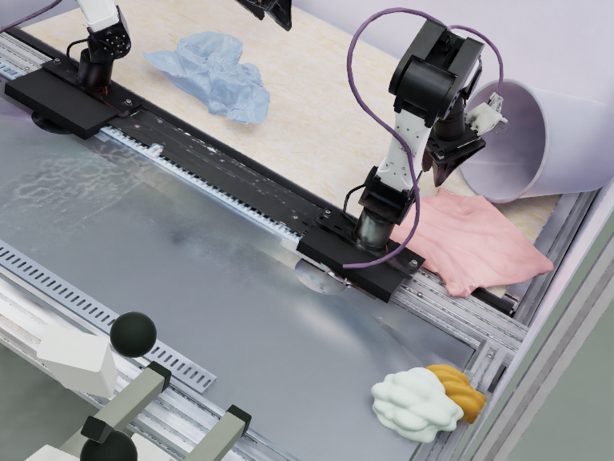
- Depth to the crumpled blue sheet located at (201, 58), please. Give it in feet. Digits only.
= 5.9
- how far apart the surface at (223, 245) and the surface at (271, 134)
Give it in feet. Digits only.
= 1.3
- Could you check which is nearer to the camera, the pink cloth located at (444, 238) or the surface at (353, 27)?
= pink cloth located at (444, 238)
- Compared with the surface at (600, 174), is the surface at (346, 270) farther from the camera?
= no
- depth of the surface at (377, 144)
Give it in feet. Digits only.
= 6.2
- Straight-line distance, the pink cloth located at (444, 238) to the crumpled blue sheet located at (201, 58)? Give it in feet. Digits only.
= 2.0
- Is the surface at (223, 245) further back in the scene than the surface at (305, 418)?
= yes
